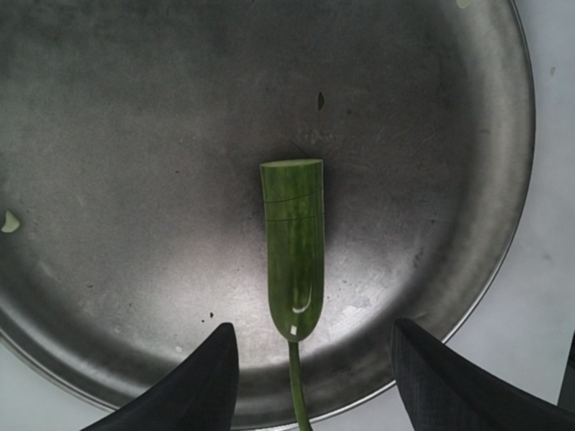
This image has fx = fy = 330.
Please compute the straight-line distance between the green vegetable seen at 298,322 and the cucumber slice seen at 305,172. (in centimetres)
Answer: Around 6.3 cm.
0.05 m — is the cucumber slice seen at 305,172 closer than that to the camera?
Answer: No.
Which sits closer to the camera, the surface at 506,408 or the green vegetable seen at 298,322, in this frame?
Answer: The surface at 506,408.
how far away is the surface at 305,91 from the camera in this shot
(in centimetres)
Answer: Around 14.7 cm.
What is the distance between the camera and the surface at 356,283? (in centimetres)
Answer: Around 16.2 cm.
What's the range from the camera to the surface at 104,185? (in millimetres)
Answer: Around 153 mm.
